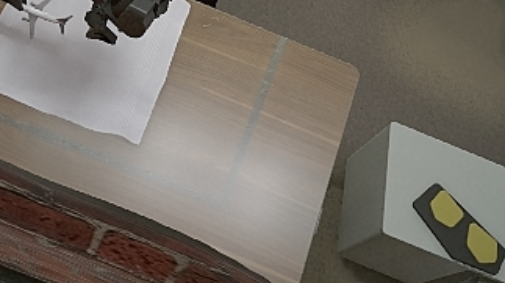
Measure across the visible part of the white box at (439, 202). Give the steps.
Physical size ≈ 45.8 cm
Opposite edges: (432, 279), (446, 142)
Apparent size = √((446 − 432)² + (279 − 142)²) = 138 px
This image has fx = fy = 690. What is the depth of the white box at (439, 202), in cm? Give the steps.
Distance from the camera = focal length × physical size ÷ apparent size = 690 × 45.8 ÷ 138 = 229.0 cm
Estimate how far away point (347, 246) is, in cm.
235.5
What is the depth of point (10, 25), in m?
1.628
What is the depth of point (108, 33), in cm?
142.2
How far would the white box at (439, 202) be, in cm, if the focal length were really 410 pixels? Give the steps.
Distance from the camera = focal length × physical size ÷ apparent size = 410 × 45.8 ÷ 138 = 136.1 cm
